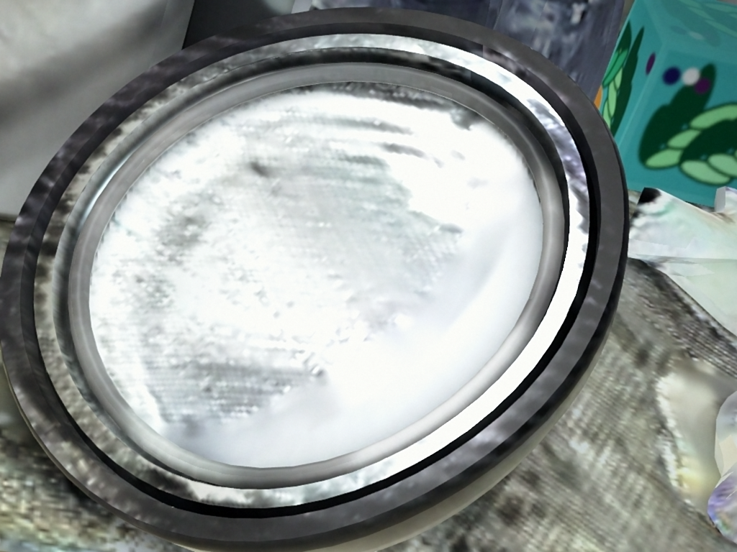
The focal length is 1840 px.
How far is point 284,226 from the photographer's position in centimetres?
74.0

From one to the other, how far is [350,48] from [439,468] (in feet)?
0.700

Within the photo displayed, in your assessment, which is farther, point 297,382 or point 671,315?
point 671,315

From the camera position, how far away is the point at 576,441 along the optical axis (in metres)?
0.826

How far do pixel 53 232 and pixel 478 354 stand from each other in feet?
0.588

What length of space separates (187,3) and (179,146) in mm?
95

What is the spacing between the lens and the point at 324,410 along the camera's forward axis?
0.684 meters

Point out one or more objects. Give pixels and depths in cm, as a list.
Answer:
- cooker lid [410,332]: 69.8 cm

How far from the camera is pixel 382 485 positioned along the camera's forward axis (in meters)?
0.642

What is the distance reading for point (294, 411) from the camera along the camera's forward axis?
2.254ft

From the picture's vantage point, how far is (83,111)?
81.9 centimetres

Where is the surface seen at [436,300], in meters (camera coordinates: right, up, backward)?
(0.026, -0.010, -0.704)

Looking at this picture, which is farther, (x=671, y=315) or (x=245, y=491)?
(x=671, y=315)

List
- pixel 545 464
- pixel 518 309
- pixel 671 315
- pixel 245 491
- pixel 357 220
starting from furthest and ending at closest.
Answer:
pixel 671 315 → pixel 545 464 → pixel 357 220 → pixel 518 309 → pixel 245 491

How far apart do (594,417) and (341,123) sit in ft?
0.626

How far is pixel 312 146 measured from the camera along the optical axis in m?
0.761

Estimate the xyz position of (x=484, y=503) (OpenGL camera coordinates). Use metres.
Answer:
(0.048, -0.095, -0.770)

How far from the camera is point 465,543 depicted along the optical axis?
2.445 ft
